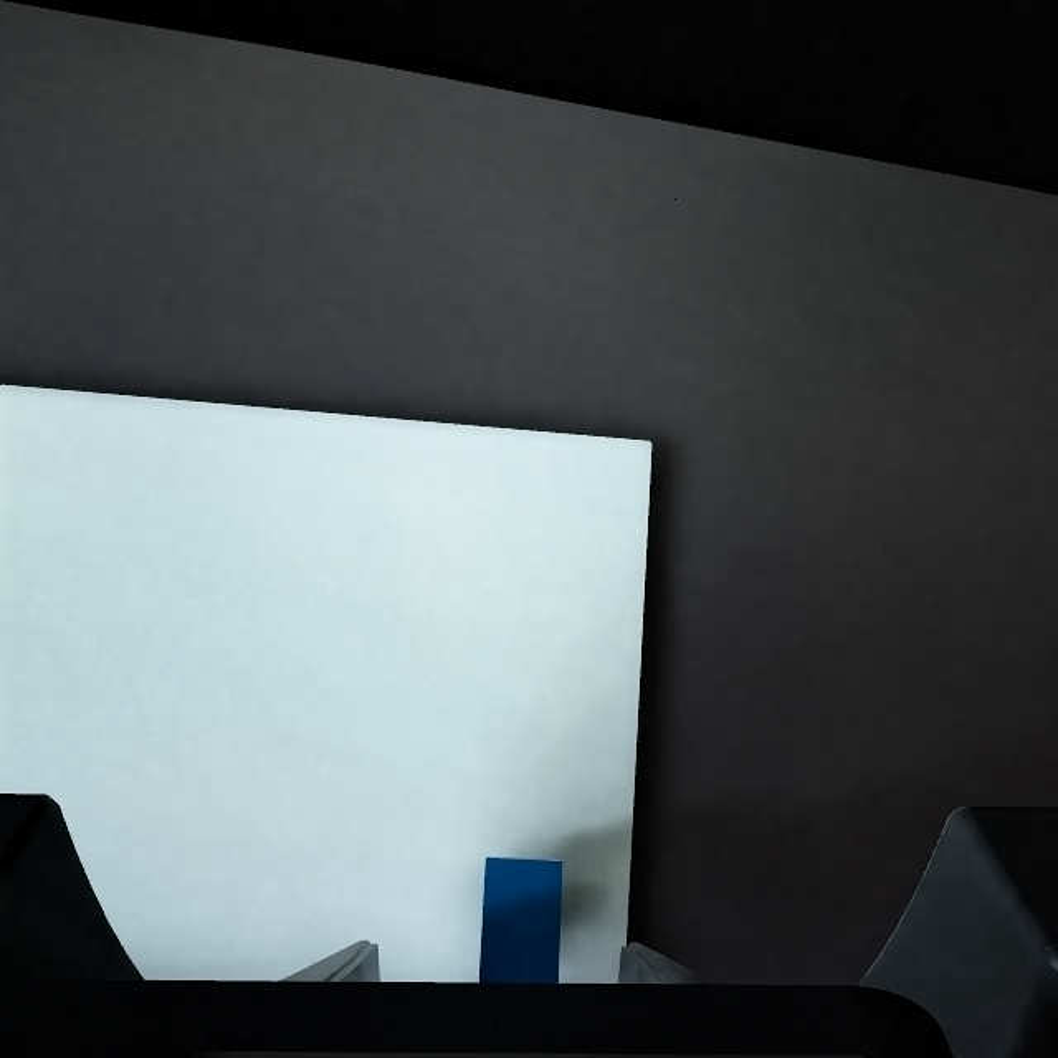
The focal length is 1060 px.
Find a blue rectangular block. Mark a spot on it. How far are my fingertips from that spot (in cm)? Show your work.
Where the fingertips would meet: pixel (499, 967), depth: about 15.5 cm
Blue rectangular block: pixel (514, 916), depth: about 15.8 cm
Forward = object depth - fingertip depth = 15.8 - 15.5 = 0.3 cm
Right of the fingertips: about 0.2 cm
Down from the fingertips: about -0.6 cm
Distance = sqrt(forward^2 + right^2 + down^2) = sqrt(0.3^2 + 0.2^2 + (-0.6)^2) = 0.7 cm
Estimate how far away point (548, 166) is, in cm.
23.3
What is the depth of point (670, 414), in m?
0.217
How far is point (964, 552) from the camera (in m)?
0.211
